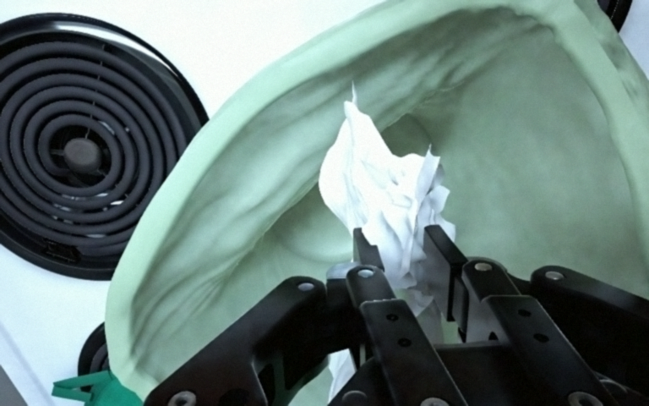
left shift needed to align gripper with the large coil stove burner at x=76, y=156?
=> yes
Along the approach direction, how far is the large coil stove burner at x=76, y=156 past the fingertips? Say it as you would aloud.
=> eight inches
